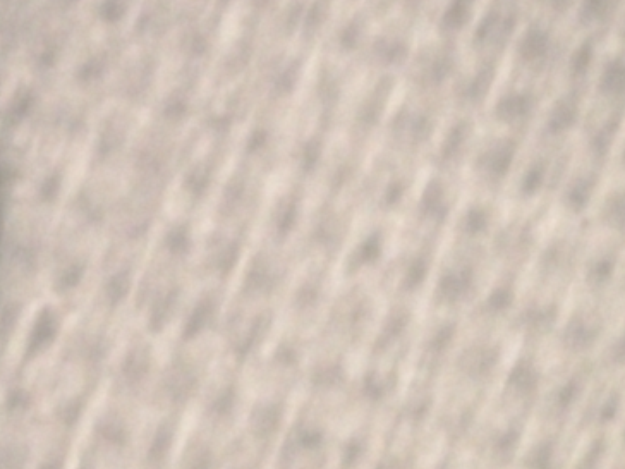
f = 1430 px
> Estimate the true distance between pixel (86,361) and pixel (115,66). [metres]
0.05 metres.
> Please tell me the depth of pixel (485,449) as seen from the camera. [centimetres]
25 centimetres.
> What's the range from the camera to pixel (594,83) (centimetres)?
26 centimetres.
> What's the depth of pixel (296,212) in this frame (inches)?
10 inches.
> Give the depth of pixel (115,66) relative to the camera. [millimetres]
253 millimetres.
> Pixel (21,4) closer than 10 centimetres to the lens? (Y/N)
N.
